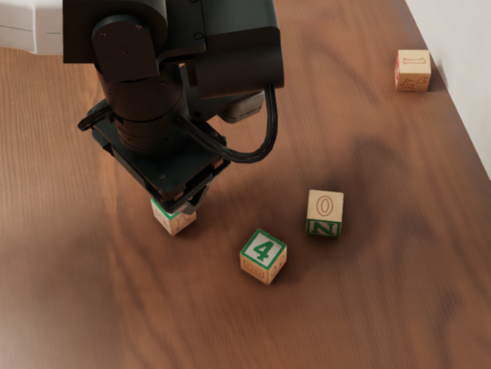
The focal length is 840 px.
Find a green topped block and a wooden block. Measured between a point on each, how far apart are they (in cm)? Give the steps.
Green topped block: at (264, 249), depth ≈ 72.0 cm
Wooden block: at (414, 71), depth ≈ 80.8 cm
Offset in the image plane ≈ 22.4 cm
Depth offset = 80.8 - 72.0 = 8.8 cm
Total distance = √(offset in the image plane² + depth offset²) = √(22.4² + 8.8²) = 24.1 cm
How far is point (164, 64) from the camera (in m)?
0.56
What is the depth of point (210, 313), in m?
0.72
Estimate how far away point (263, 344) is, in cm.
70.3
